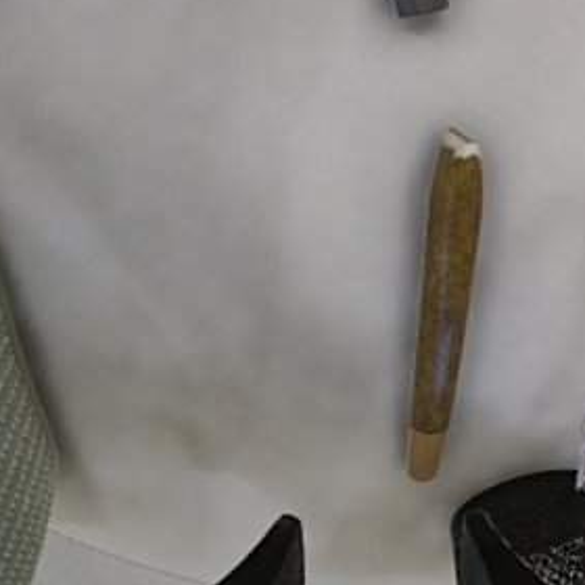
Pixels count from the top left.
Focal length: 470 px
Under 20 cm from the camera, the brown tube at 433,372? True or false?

true

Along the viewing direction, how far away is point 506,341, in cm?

Approximately 14.1 cm.

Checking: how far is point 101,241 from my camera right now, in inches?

Looks like 5.7 in.

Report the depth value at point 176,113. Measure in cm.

I'd say 11.8 cm.

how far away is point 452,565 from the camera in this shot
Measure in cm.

About 23.4 cm from the camera.

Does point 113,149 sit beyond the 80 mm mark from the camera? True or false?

true

